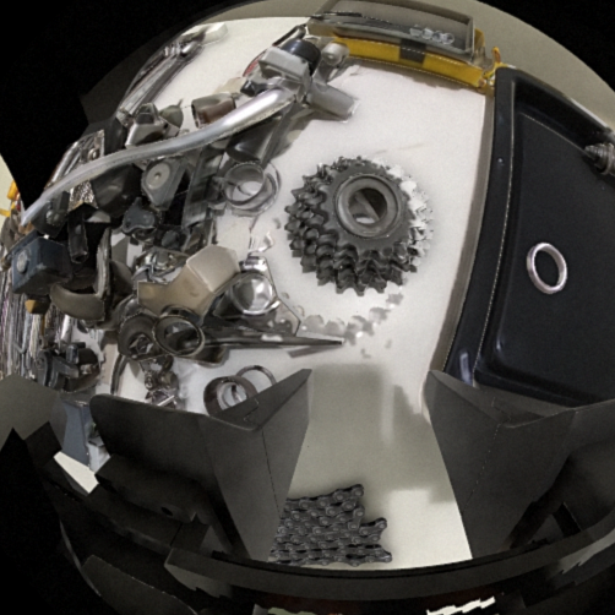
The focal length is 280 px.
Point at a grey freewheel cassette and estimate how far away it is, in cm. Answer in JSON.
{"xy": [369, 245], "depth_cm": 15.0}
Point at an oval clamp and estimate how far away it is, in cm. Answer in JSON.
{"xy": [136, 327], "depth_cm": 16.2}
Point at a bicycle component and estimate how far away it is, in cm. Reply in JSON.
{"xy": [65, 229], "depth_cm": 12.7}
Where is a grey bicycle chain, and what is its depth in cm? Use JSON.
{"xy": [338, 512], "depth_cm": 16.0}
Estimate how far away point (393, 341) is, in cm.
17.5
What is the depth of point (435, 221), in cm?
18.0
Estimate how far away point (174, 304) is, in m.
0.133
